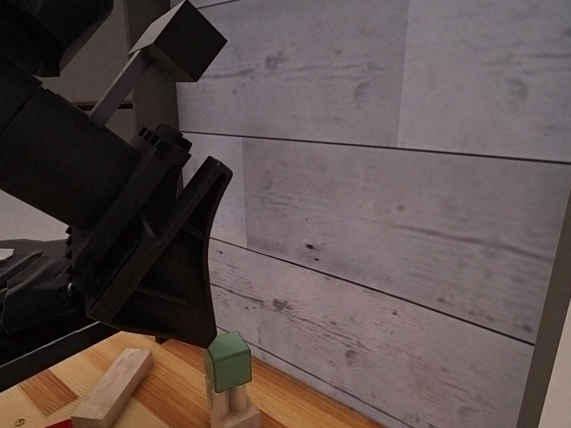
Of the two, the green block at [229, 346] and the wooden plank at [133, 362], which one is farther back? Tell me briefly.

That would be the wooden plank.

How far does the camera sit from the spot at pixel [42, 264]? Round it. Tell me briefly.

It's about 0.59 metres away.

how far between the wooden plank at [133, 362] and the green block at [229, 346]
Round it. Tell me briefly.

Roughly 0.14 metres in a straight line.

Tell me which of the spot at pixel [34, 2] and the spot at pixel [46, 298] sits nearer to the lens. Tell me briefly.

Closer: the spot at pixel [34, 2]

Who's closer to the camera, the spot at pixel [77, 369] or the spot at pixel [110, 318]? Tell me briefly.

The spot at pixel [110, 318] sits closer.

